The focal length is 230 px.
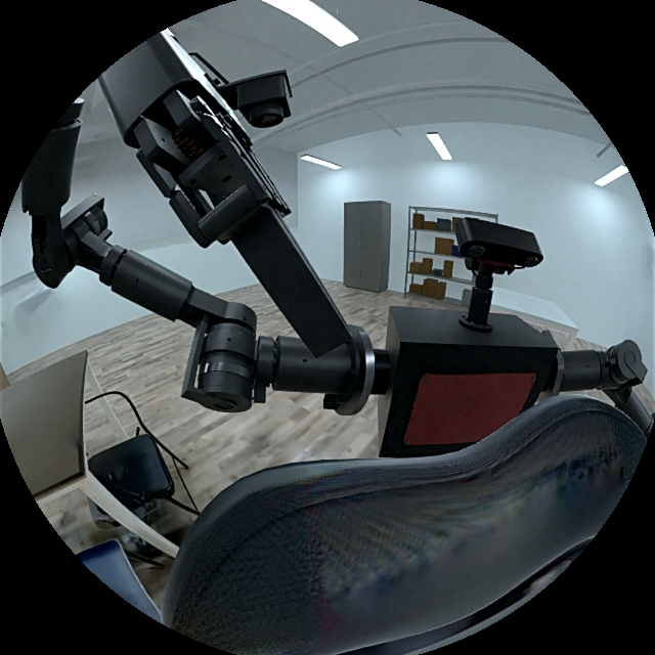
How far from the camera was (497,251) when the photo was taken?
0.841 ft

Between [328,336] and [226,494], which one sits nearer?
[226,494]

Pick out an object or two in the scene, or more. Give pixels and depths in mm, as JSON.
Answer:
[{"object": "black chair", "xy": [124, 479], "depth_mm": 559}]

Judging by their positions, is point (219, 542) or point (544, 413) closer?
point (219, 542)

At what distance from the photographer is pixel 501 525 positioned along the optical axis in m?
0.063

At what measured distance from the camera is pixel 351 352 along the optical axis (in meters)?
0.381

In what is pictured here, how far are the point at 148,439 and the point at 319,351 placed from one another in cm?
120.0

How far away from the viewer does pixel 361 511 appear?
7.7 centimetres

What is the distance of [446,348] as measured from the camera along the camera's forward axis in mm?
304

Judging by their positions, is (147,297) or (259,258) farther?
(147,297)

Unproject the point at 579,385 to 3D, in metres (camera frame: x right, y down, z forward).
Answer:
(0.539, 0.123, 0.278)

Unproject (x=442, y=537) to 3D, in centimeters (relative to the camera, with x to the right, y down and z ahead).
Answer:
(5.2, 9.5, 6.6)

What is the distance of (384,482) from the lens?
90mm

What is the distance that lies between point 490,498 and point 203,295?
41.2cm

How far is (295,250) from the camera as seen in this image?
3.94 inches

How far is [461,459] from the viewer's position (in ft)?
0.341

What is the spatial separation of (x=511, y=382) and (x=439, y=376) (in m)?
0.145

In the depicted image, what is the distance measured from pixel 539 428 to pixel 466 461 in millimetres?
59
